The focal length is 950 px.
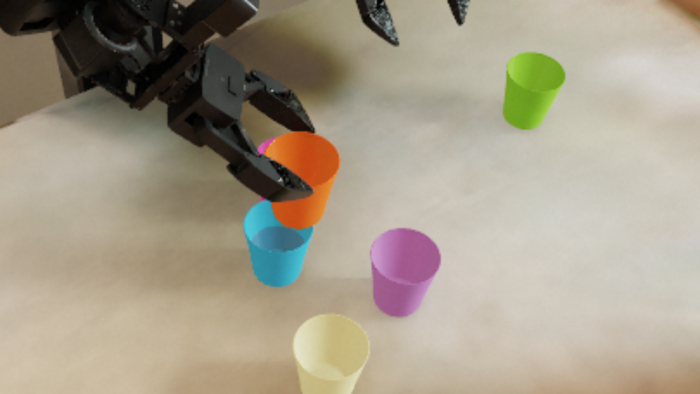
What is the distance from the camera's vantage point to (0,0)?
0.799 m

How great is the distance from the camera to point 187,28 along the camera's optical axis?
0.829 metres

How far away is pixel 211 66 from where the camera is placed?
2.930 ft

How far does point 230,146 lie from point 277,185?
0.196 feet

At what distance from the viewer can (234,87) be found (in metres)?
0.899

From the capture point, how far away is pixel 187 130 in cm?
89.1

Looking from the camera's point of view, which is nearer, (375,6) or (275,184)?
(275,184)

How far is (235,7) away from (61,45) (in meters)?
0.171

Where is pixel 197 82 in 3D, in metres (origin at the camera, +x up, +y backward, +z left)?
(0.106, -0.878, 0.140)

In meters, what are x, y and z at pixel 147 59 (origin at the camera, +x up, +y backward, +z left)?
(0.218, -1.508, 0.321)

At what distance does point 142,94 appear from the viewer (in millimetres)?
881

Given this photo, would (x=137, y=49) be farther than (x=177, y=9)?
Yes

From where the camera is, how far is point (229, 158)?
89.8 cm

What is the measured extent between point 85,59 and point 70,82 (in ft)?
2.292

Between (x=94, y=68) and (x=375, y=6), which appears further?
(x=375, y=6)

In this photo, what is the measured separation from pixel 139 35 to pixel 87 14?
54 mm

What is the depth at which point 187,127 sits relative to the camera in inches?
34.94
